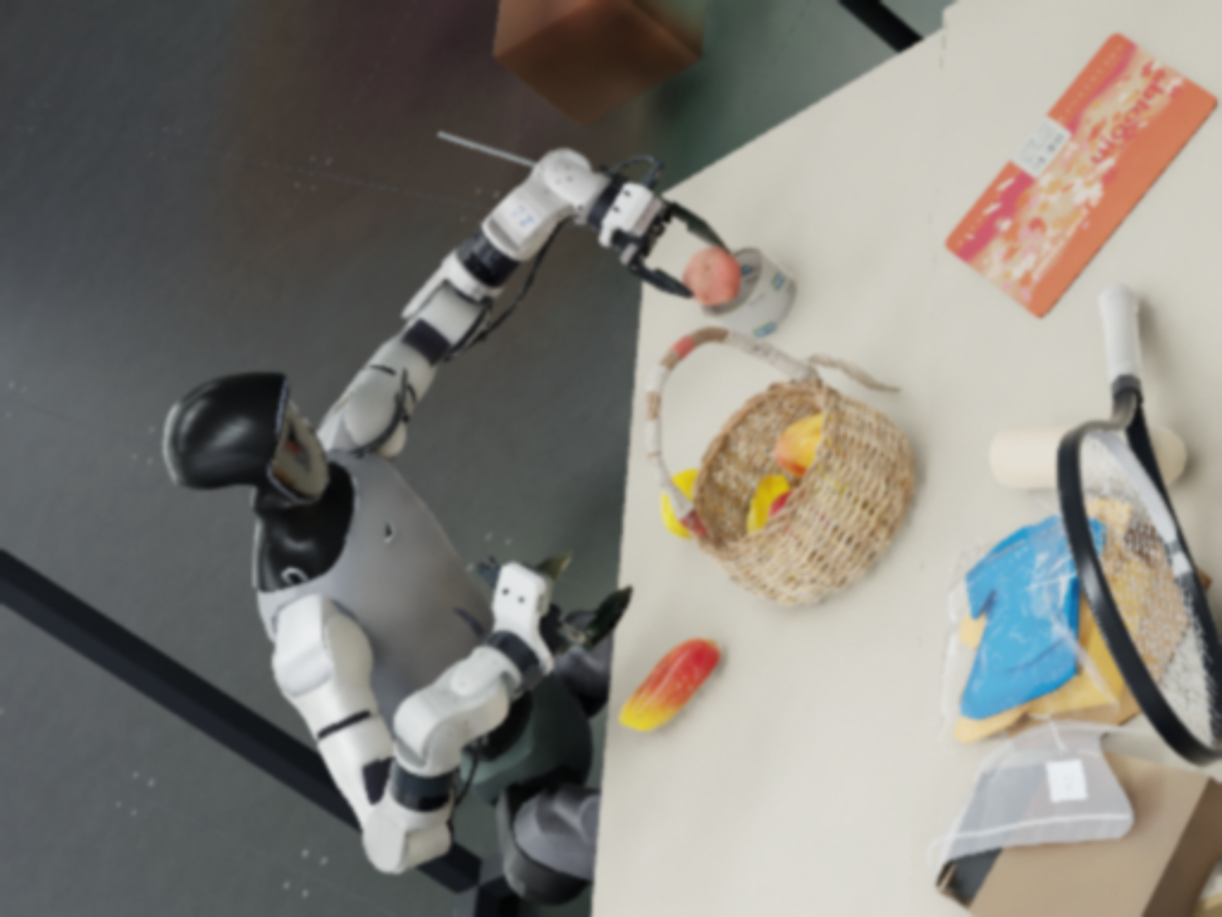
Not the pixel distance, the real one: how far is the pink peach at (712, 268) from the wicker basket at (865, 469), in m? 0.32 meters
Jaw opening for the pink peach at (712, 268), in m? 0.06 meters
Which is nearer to us in this shot, the frosted plastic bag at (1003, 808) or the pink peach at (712, 268)? the frosted plastic bag
Any idea how far the red printed mouse mat at (1089, 151) is from the frosted plastic bag at (1003, 808), in m? 0.76 meters
Depth reading at the wicker basket at (865, 469), in m? 4.27 meters
